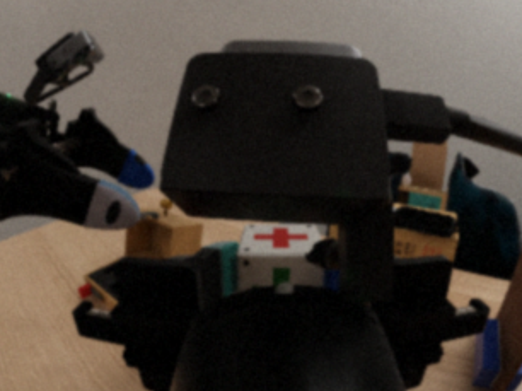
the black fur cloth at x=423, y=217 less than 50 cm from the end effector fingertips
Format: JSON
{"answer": true}

